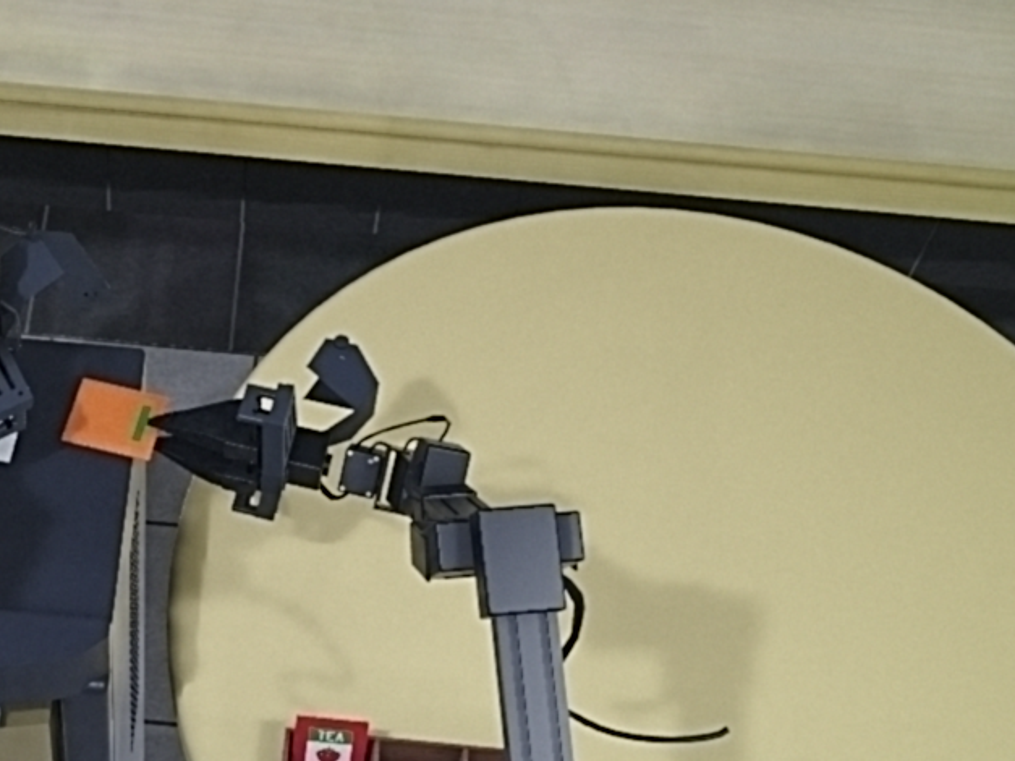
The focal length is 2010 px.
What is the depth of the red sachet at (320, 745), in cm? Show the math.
Real size ≈ 6.4 cm
Opposite edges: (293, 743), (365, 750)
Apparent size = √((365 − 293)² + (750 − 743)²) = 72 px
Depth = focal length × real size ÷ apparent size = 2010 × 6.4 ÷ 72 = 178.7 cm
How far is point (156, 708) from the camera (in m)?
2.630
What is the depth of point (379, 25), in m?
2.287
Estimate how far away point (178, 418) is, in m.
1.658
